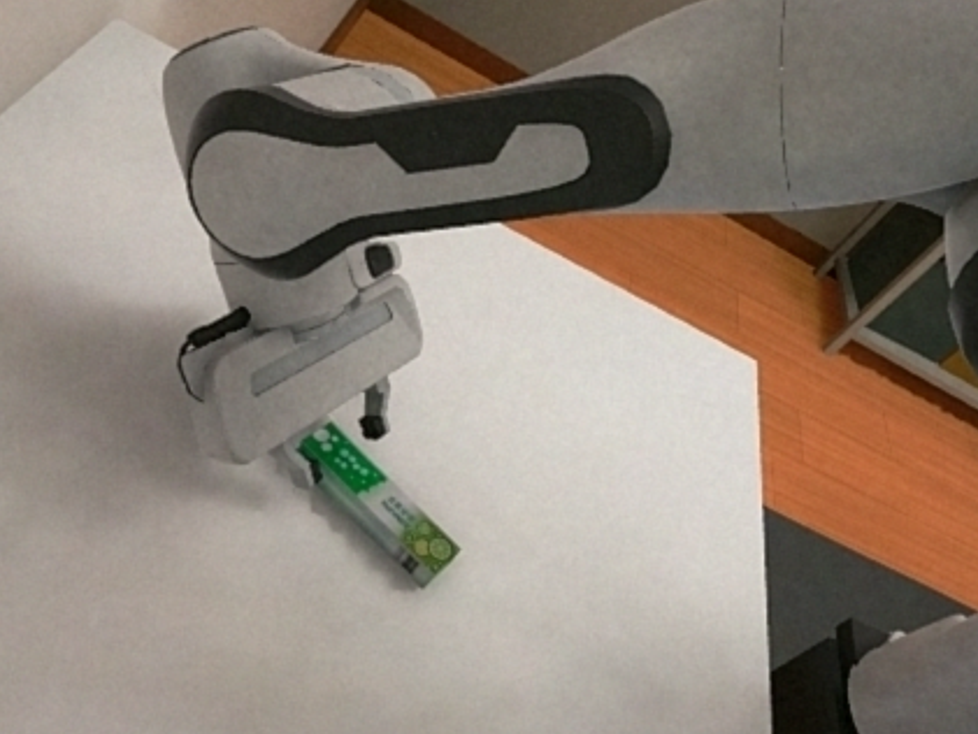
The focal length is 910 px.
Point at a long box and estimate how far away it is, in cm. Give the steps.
Location: (370, 502)
Edge pixels: (309, 436), (443, 571)
Size in pixels = √((443 - 309)² + (571 - 436)²) = 190 px
Actual size ≈ 14.2 cm
Depth = focal length · actual size / size in pixels = 910 · 14.2 / 190 = 68.0 cm
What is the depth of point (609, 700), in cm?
70.4
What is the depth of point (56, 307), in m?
0.677
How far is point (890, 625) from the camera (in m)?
2.155
